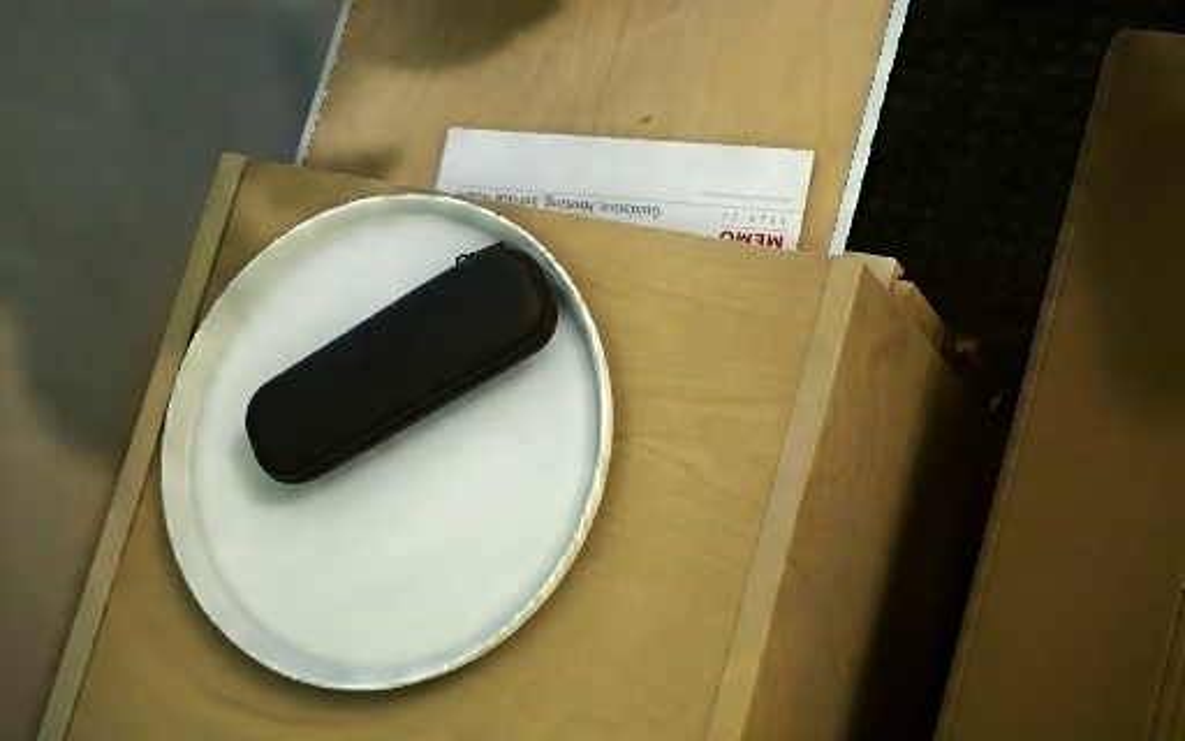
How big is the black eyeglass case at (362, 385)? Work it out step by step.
Actual size ≈ 18.2 cm
Opposite edges: (253, 451), (545, 275)
Size in the image = √((545 − 253)² + (451 − 275)²) = 341 px
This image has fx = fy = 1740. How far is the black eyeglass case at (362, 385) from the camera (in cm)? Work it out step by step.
Distance = focal length × actual size / size in the image = 1740 × 18.2 / 341 = 92.9 cm
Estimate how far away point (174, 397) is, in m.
0.969
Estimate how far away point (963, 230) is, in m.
1.609
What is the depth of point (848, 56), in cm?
92.5
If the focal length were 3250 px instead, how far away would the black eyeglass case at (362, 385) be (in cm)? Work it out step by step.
Distance = focal length × actual size / size in the image = 3250 × 18.2 / 341 = 173.5 cm
